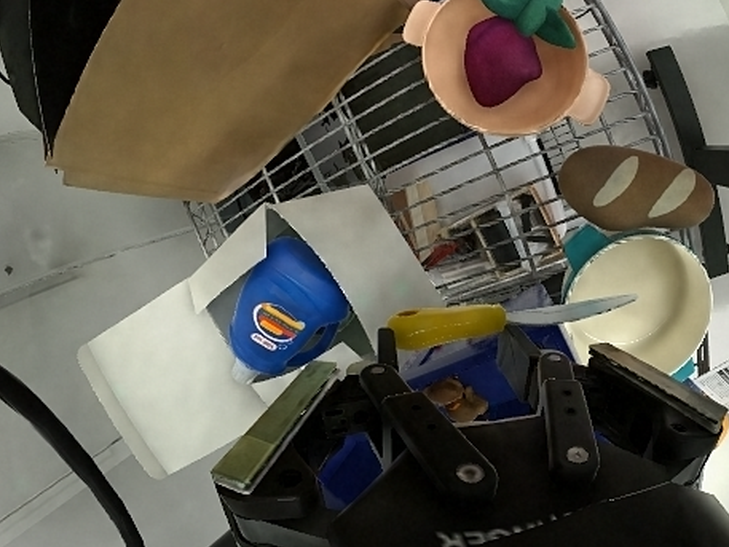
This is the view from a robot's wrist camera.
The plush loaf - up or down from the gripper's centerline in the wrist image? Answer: up
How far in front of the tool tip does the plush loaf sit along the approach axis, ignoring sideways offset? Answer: roughly 4.1 centimeters
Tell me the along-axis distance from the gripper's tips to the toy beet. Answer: roughly 8.5 centimeters
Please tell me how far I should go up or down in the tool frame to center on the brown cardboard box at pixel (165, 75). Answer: up 16.0 centimeters
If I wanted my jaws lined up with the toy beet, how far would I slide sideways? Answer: right 5.5 centimeters
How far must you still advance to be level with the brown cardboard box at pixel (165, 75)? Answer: roughly 8.0 centimeters
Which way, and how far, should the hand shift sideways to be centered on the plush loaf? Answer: right 14.4 centimeters
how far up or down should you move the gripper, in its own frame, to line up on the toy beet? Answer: up 16.5 centimeters
